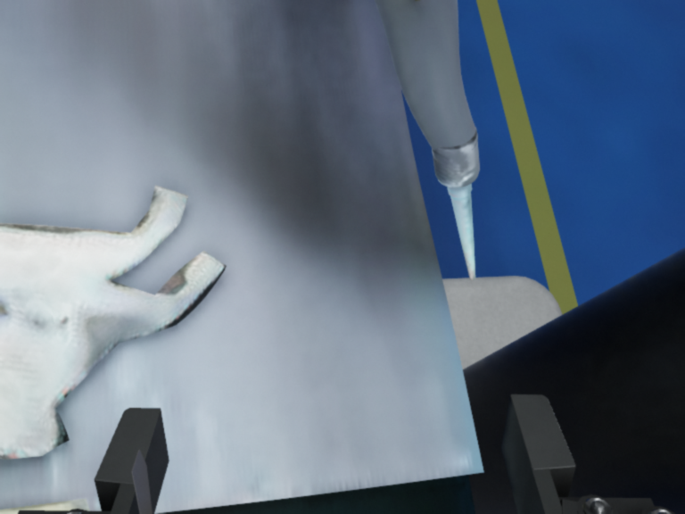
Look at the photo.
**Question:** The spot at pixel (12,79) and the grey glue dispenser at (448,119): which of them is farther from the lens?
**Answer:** It would be the spot at pixel (12,79).

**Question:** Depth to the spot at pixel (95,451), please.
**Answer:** Depth: 281 mm.

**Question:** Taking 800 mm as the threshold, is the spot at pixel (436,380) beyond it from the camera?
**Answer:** Nope

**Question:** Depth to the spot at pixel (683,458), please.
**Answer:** Maybe 294 mm.

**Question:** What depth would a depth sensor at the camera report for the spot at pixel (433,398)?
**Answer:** It's roughly 329 mm from the lens.

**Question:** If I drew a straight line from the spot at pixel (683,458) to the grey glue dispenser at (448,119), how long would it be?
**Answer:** Roughly 172 mm in a straight line.

